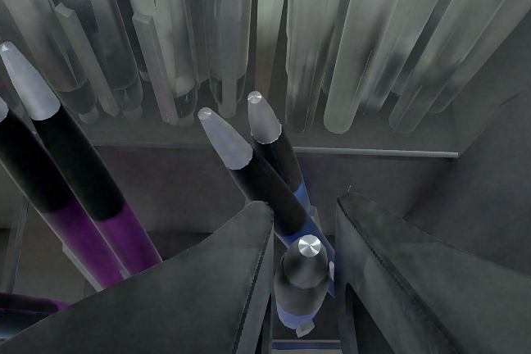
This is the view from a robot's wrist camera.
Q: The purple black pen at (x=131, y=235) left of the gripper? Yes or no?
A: Yes
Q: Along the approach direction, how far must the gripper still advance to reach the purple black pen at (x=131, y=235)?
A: 0.055 m
